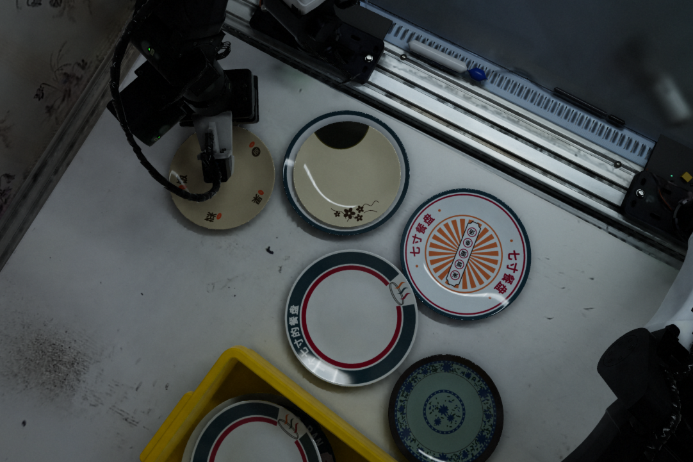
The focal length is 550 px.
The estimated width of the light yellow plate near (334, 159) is 15.4 centimetres.
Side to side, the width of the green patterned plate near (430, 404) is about 15.4 centimetres.
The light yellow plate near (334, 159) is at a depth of 80.8 centimetres.
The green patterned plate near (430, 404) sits 75.2 centimetres from the camera.
